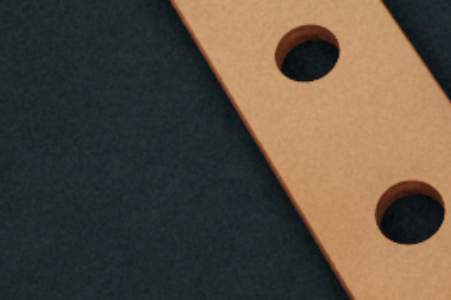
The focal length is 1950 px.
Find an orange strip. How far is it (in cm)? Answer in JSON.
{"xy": [336, 182], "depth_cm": 32.3}
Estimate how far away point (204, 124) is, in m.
0.340
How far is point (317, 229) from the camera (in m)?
0.319
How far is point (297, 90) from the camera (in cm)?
33.3
